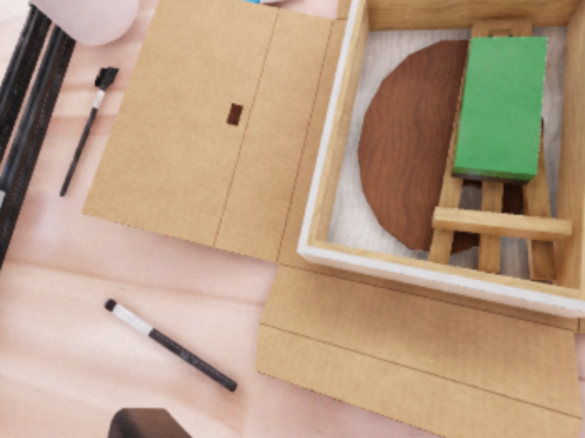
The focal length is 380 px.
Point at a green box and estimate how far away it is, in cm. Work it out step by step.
Position in the image: (502, 72)
Opposite edges: (492, 181), (509, 36)
Span in the image = sqrt((509 - 492)**2 + (181 - 36)**2) = 146 px
Actual span ~ 9.7 cm
Depth = focal length * actual span / span in the image = 380 * 9.7 / 146 = 25.2 cm
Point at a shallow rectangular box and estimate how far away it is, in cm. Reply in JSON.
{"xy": [574, 35], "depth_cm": 25.1}
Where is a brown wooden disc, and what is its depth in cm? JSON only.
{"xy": [415, 164], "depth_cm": 26.9}
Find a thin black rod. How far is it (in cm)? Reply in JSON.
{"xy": [137, 323], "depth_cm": 30.6}
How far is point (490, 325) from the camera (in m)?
0.229
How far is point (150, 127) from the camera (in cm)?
31.6
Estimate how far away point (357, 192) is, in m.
0.281
